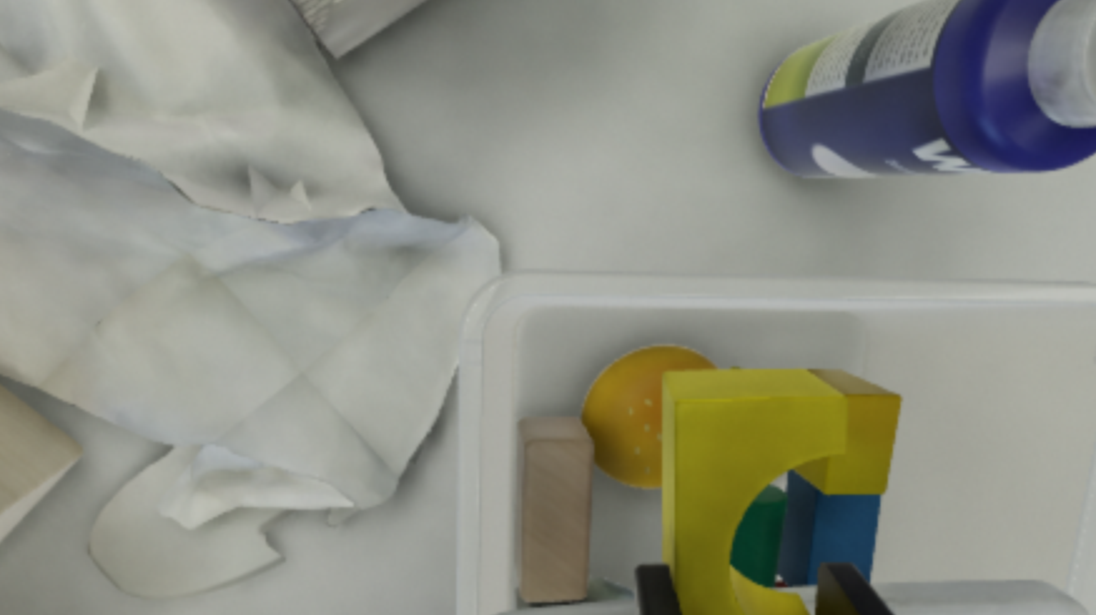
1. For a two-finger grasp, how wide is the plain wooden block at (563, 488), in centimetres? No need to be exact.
approximately 3 centimetres
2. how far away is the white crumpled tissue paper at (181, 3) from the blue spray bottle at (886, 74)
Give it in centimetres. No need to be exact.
approximately 20 centimetres
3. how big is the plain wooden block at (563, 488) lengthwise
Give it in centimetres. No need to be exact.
approximately 7 centimetres
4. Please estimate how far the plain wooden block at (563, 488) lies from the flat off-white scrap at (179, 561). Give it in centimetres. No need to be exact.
approximately 16 centimetres
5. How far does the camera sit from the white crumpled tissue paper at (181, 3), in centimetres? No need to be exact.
approximately 24 centimetres
